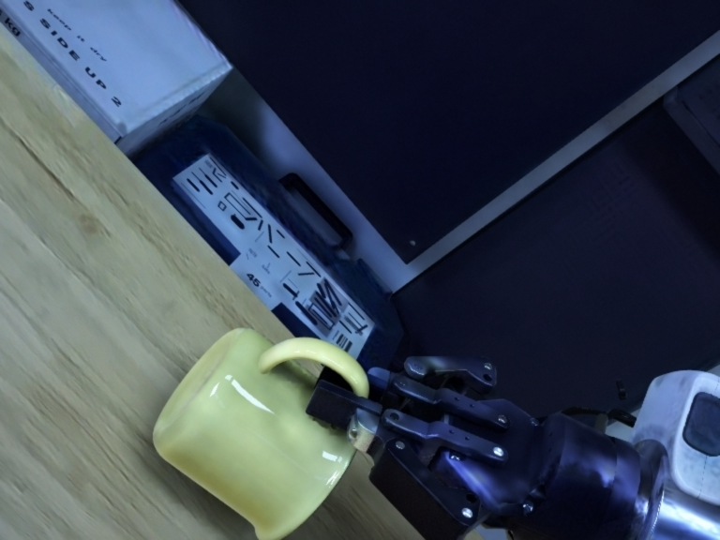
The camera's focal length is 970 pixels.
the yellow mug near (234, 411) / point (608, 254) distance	78.6 centimeters
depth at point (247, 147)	127.9 centimeters
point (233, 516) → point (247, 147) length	76.7 centimeters
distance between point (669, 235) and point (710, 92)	17.8 centimeters
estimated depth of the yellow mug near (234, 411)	50.5 centimeters
